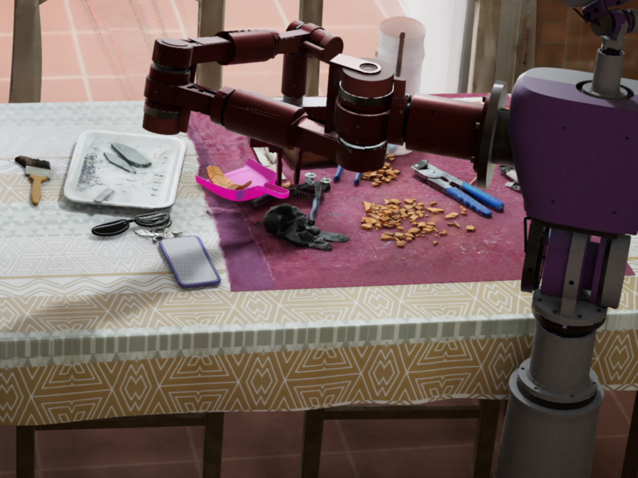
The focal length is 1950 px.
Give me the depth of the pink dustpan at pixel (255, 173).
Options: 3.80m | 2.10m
3.80m
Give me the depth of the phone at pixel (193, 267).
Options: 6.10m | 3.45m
3.45m
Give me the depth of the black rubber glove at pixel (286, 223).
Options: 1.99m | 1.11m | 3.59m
3.59m
